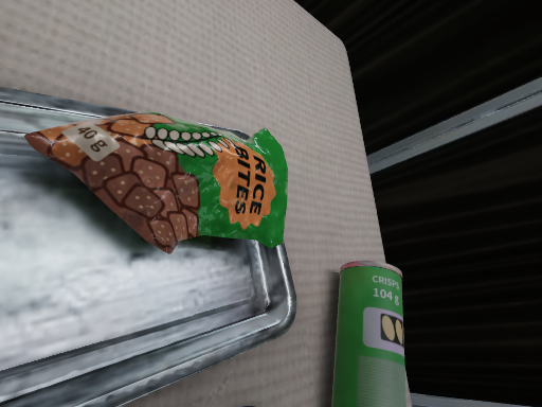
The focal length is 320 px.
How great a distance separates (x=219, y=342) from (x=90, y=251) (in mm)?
109

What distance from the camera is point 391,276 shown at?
0.33 m

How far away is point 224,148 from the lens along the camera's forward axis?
8.21 inches

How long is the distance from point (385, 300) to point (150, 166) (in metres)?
0.25

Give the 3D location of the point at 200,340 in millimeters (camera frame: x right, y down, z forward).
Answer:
(-51, 100, 237)

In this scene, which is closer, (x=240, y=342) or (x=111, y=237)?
(x=111, y=237)

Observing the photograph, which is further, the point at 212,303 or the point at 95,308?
the point at 212,303

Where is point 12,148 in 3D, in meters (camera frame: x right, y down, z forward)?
(-0.157, -0.033, 0.197)

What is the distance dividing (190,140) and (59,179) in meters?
0.09

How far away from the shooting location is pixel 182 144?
194mm

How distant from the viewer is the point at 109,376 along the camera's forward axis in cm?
19.0

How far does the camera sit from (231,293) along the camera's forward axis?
27.1cm

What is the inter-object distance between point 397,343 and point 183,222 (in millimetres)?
228

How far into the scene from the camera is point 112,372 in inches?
7.65

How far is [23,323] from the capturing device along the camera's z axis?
17.6 centimetres

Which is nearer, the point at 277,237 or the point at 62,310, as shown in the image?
the point at 62,310

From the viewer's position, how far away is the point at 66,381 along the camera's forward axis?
0.18 metres
